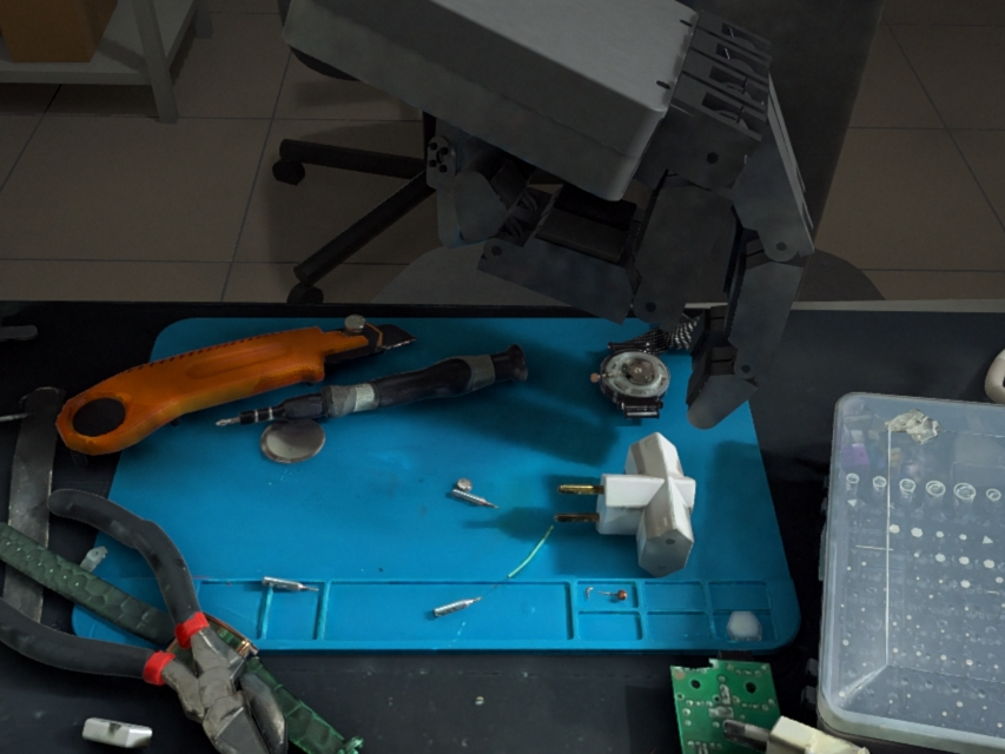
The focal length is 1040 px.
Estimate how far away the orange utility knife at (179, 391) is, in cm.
47.8
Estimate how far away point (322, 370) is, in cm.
50.2
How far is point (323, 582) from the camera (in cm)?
42.7
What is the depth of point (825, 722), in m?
0.35
